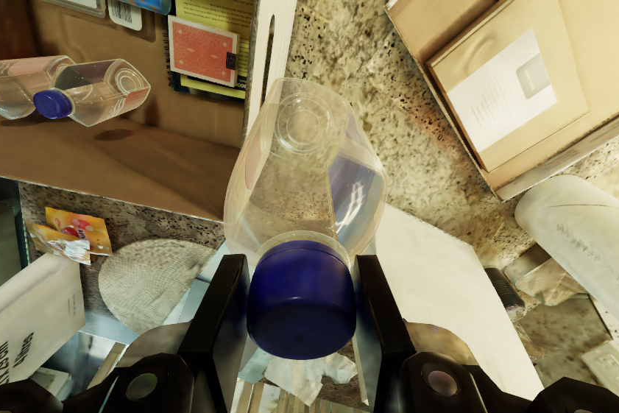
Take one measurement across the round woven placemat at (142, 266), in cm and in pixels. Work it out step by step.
Physical size ≈ 15.7 cm
Edge pixels: (118, 248), (182, 296)
Size in pixels = √((182 − 118)² + (296 − 248)²) = 80 px
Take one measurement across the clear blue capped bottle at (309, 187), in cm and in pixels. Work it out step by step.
Physical size ≈ 5.6 cm
Edge pixels: (237, 159), (381, 216)
Size in pixels = √((381 − 237)² + (216 − 159)²) = 155 px
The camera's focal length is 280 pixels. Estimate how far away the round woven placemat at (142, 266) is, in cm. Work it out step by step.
Depth = focal length × physical size ÷ size in pixels = 280 × 15.7 ÷ 80 = 55.0 cm
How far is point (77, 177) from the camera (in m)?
0.32
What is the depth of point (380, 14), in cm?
41.1
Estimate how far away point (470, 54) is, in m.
0.41
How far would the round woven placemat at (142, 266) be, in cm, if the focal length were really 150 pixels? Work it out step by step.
Depth = focal length × physical size ÷ size in pixels = 150 × 15.7 ÷ 80 = 29.4 cm
